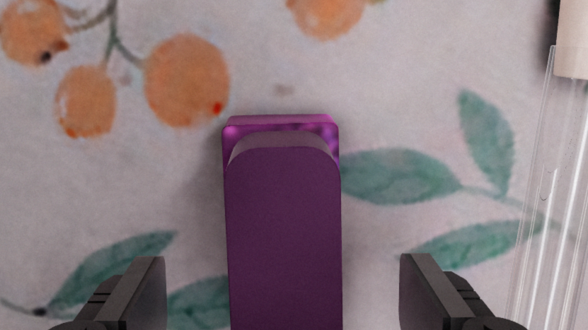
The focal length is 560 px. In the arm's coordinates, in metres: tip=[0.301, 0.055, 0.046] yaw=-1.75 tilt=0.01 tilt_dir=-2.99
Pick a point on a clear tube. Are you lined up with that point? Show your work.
Clear tube: at (577, 76)
Going straight down, the gripper lands at: (281, 269)
Offset right in the picture ~ 0.082 m
Offset up in the picture ~ 0.053 m
Picture right, in the arm's axes = (cos(yaw), sin(yaw)) = (cos(-1.75), sin(-1.75)) = (-0.178, -0.984)
Picture up, in the arm's axes = (-sin(yaw), cos(yaw)) = (0.984, -0.178)
Move = offset right * picture right + offset up * picture up = 0.082 * (-0.178, -0.984) + 0.053 * (0.984, -0.178) = (0.038, -0.090) m
New position = tip + move = (0.301, 0.055) + (0.038, -0.090) = (0.339, -0.035) m
Distance to move = sqrt(0.038**2 + (-0.090)**2) = 0.098 m
Lined up (within 0.02 m)? 0.098 >= 0.02, so no
